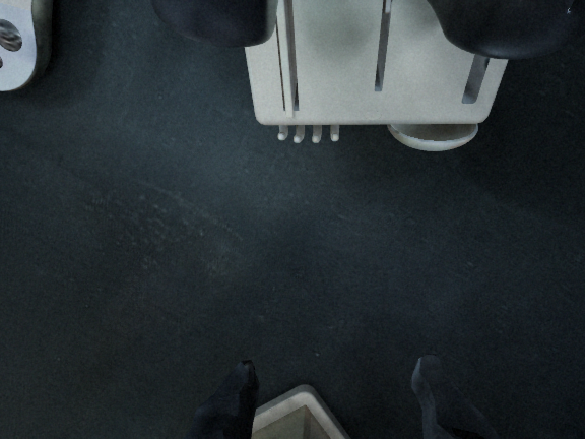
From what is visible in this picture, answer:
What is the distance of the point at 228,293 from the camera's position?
0.759 feet

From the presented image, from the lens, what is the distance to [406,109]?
0.319ft

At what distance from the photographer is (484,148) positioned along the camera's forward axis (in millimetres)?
195

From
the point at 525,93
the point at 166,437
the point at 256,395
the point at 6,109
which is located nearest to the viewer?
the point at 256,395

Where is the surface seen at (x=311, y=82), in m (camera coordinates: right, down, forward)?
(0.006, -0.038, 0.094)

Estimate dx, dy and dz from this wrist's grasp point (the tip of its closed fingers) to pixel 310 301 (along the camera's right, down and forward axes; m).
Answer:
(-0.002, 0.007, 0.116)

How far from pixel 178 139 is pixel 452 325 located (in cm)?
21.3

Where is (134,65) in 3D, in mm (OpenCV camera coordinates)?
(-89, -88, 205)

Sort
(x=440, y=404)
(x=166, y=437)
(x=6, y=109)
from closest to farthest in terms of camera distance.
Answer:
(x=440, y=404), (x=6, y=109), (x=166, y=437)

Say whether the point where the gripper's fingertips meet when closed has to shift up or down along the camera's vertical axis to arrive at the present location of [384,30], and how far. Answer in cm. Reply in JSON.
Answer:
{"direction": "up", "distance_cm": 9.8}

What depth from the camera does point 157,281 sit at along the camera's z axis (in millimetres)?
234

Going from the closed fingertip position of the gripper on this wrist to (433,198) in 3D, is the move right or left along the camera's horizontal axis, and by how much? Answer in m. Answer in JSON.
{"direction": "right", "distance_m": 0.073}

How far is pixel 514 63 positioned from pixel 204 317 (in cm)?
24.6

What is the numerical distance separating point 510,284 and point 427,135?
149mm

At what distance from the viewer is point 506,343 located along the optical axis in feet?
0.727

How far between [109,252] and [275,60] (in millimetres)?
191

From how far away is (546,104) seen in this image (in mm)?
187

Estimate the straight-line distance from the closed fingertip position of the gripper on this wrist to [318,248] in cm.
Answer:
11.1

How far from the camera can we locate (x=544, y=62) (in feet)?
0.597

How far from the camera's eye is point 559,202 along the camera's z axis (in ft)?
0.649

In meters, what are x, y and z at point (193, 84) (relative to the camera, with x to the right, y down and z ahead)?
(-0.056, -0.078, 0.204)

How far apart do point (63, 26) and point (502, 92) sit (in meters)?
0.251

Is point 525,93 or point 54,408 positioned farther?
point 54,408

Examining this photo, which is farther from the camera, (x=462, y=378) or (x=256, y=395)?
(x=462, y=378)

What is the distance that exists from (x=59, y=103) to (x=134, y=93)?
1.76 inches

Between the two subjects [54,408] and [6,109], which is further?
[54,408]

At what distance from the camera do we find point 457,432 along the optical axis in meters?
0.082
